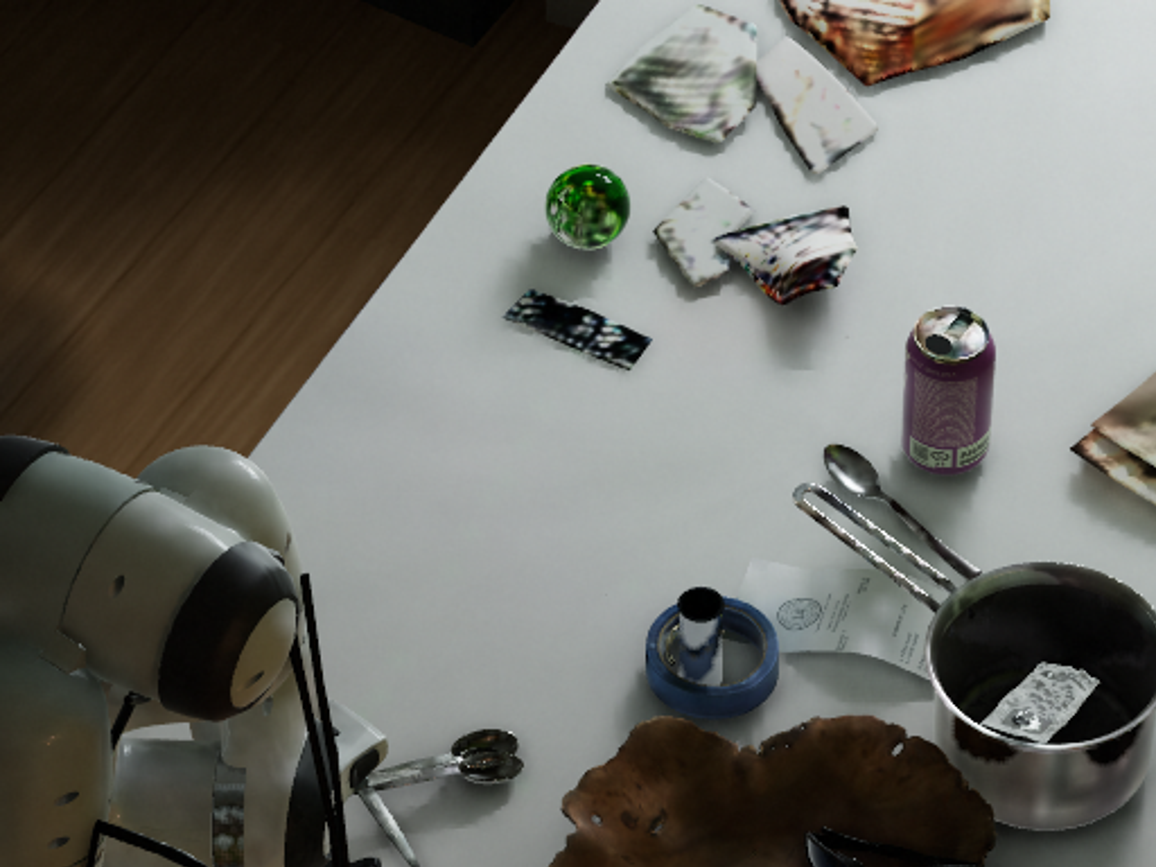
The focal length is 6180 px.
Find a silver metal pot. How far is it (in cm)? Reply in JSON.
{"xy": [1066, 622], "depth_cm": 437.8}
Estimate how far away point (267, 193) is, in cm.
577.2
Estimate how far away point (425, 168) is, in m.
5.800
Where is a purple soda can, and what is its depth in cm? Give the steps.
Position in the image: (947, 375)
Opposite edges: (944, 473), (952, 304)
Apparent size = √((952 - 944)² + (473 - 304)²) = 169 px
True size ≈ 12.8 cm
Depth = focal length · true size / apparent size = 6180 · 12.8 / 169 = 468.1 cm
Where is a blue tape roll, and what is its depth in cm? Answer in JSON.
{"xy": [757, 633], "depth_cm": 441.3}
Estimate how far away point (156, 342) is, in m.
5.637
